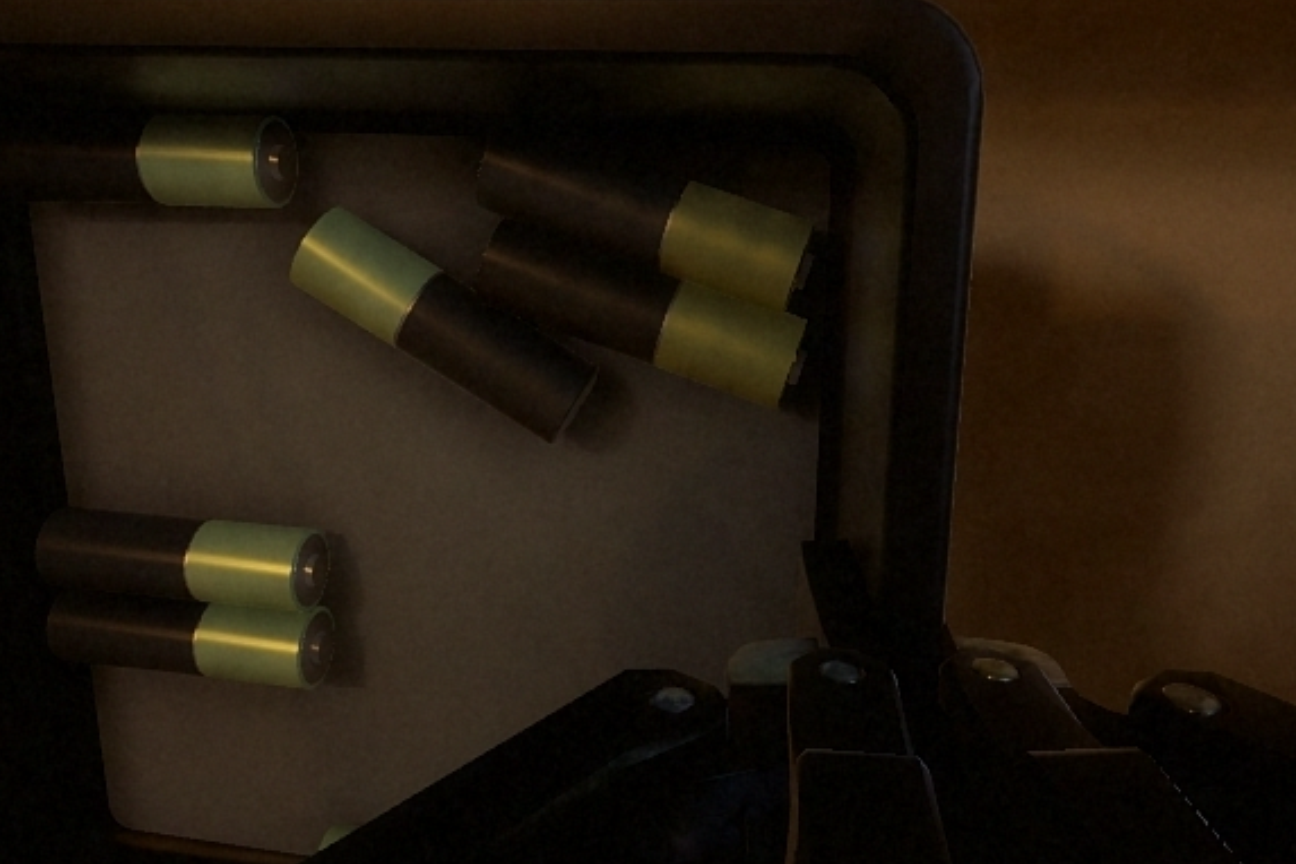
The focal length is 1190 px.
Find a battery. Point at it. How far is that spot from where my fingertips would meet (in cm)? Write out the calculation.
Where the fingertips would meet: pixel (846, 604), depth: about 17.2 cm
Battery: pixel (709, 254), depth: about 16.7 cm
Ahead = object depth - fingertip depth = 16.7 - 17.2 = -0.5 cm
Right of the fingertips: about -2.0 cm
Down from the fingertips: about -5.0 cm
Distance = sqrt(ahead^2 + right^2 + down^2) = sqrt((-0.5)^2 + (-2.0)^2 + (-5.0)^2) = 5.4 cm
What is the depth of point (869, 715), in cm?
11.6
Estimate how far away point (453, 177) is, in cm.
18.6
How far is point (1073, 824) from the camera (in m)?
0.09
